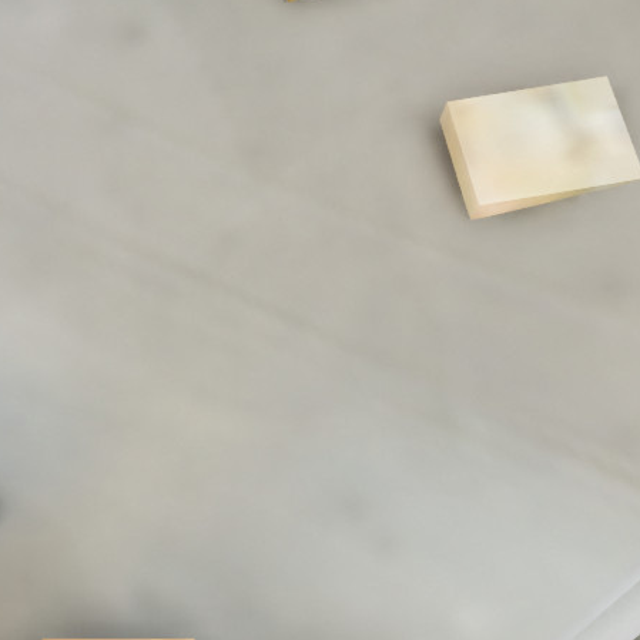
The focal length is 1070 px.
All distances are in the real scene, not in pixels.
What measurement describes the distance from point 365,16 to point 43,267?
4.9cm

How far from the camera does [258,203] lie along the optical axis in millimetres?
113

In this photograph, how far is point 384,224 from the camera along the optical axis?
114mm

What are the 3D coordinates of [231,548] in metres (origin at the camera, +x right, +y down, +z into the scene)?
(-0.008, 0.020, 0.094)

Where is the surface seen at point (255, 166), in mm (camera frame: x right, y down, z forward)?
(-7, -17, 115)

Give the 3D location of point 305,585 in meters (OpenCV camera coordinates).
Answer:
(-0.001, 0.023, 0.093)

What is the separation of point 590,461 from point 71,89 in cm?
6.2

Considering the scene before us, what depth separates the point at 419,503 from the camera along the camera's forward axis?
9.7 cm

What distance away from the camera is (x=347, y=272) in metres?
0.111

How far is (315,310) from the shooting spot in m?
0.108

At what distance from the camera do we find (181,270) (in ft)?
0.351

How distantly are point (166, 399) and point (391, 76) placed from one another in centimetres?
4.7

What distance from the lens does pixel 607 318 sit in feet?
0.353

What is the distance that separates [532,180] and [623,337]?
19 mm

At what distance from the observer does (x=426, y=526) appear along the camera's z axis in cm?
9.6

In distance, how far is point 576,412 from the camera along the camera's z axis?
103 mm
